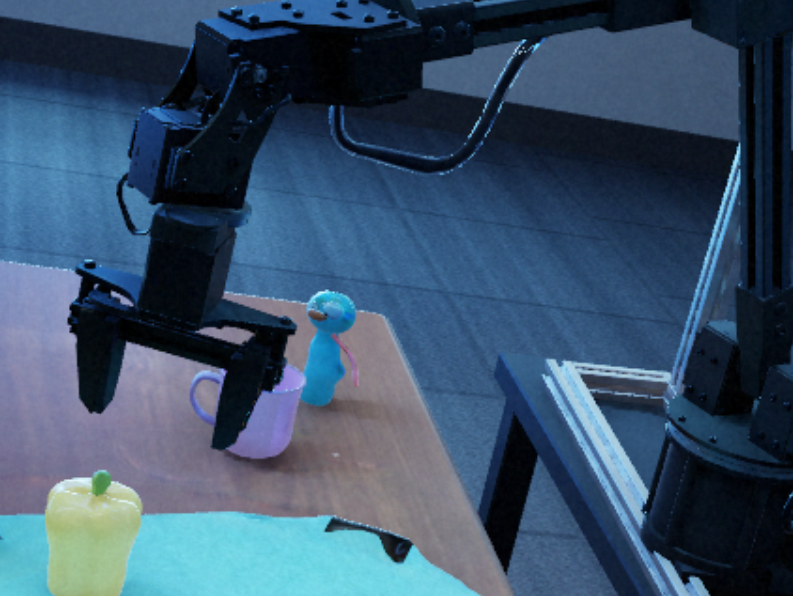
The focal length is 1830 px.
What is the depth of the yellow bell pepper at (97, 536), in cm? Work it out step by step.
Actual size ≈ 4.3 cm
Opposite edges: (45, 529), (134, 542)
Apparent size = √((134 - 45)² + (542 - 529)²) = 90 px
Distance from the camera = focal length · actual size / apparent size = 1830 · 4.3 / 90 = 87.4 cm
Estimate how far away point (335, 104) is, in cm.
78.2
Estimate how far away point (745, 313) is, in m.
1.037
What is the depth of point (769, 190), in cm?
98.1
